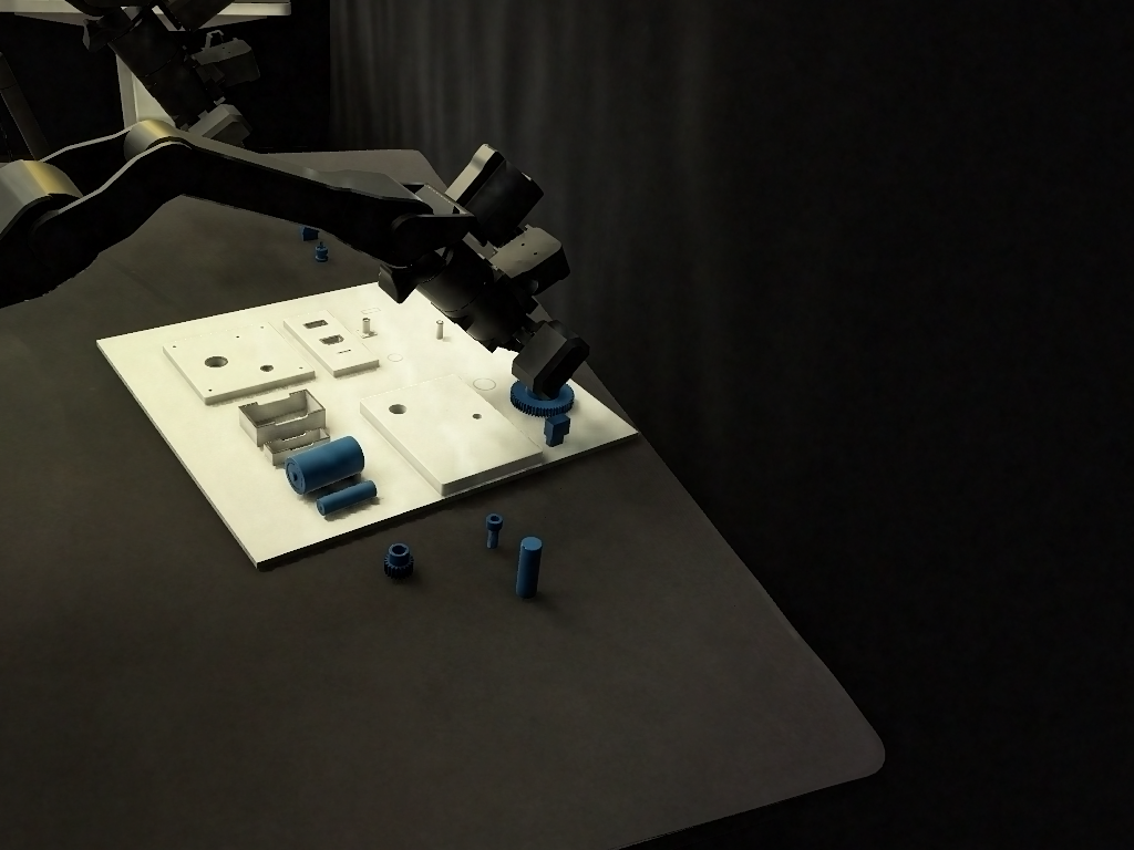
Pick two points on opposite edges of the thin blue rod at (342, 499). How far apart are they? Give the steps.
Physical size ~ 5.2 cm
Edge pixels: (318, 508), (376, 487)
Size in pixels = sqrt((376 - 318)**2 + (508 - 487)**2) = 62 px
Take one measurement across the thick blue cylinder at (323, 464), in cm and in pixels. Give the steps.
Physical size ~ 6.5 cm
Edge pixels: (288, 478), (361, 450)
Size in pixels = sqrt((361 - 288)**2 + (478 - 450)**2) = 78 px
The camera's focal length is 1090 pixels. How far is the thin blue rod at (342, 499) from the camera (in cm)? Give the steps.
Depth = focal length * physical size / size in pixels = 1090 * 5.2 / 62 = 91.4 cm
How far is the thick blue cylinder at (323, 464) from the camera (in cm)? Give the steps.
Depth = focal length * physical size / size in pixels = 1090 * 6.5 / 78 = 90.8 cm
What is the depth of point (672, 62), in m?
1.616
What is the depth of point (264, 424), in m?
0.950
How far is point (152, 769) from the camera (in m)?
0.676
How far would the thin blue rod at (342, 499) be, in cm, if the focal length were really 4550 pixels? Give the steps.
Depth = focal length * physical size / size in pixels = 4550 * 5.2 / 62 = 381.6 cm
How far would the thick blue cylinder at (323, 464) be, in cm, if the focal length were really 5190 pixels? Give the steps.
Depth = focal length * physical size / size in pixels = 5190 * 6.5 / 78 = 432.5 cm
